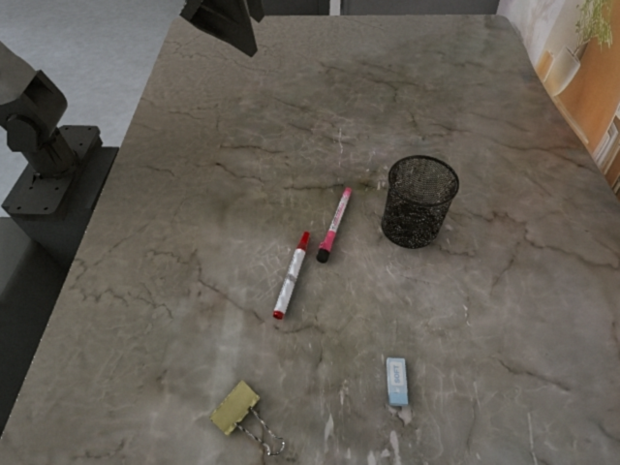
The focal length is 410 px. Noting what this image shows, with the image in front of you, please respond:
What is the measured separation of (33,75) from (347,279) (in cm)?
49.9

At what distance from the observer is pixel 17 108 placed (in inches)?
20.92

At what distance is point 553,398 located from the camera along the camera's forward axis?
0.456 m

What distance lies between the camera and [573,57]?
2.443ft

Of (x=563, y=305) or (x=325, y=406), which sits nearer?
(x=325, y=406)

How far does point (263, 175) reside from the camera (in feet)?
2.190

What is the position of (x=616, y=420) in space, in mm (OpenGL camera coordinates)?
(329, -202, -442)

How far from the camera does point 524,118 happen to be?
752 mm

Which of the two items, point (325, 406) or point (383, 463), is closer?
point (383, 463)

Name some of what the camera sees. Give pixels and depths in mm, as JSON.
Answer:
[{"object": "light blue small block", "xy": [396, 374], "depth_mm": 464}, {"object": "black mesh pen cup", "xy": [392, 230], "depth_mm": 570}, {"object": "white marker", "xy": [294, 275], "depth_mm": 538}]

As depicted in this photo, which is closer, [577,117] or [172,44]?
[577,117]

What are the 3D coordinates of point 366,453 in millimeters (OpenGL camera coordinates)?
(58, -228, -424)

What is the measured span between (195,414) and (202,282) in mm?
166

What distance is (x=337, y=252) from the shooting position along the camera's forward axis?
57.6cm

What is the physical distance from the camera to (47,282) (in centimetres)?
73.3

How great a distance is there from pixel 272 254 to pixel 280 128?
27.2 centimetres

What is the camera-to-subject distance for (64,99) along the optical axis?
1.941 ft

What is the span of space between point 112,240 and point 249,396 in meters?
0.308
